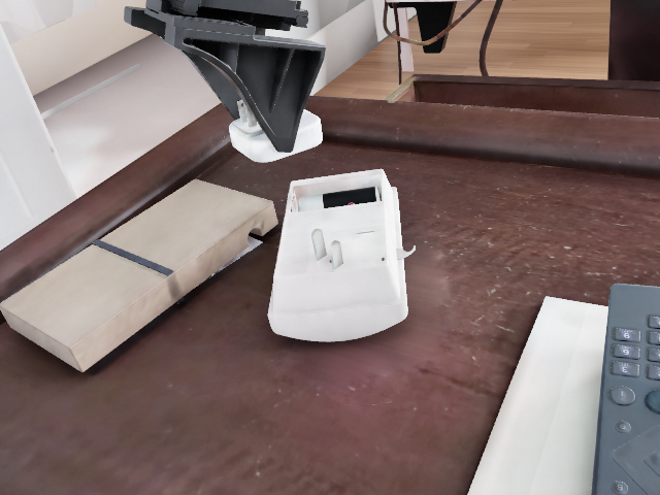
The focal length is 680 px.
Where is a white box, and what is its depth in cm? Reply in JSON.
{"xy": [359, 268], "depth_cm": 34.2}
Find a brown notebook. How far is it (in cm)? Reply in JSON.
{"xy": [175, 255], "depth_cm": 41.9}
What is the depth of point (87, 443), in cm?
33.2
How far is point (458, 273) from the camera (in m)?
0.390
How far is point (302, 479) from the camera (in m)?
0.293
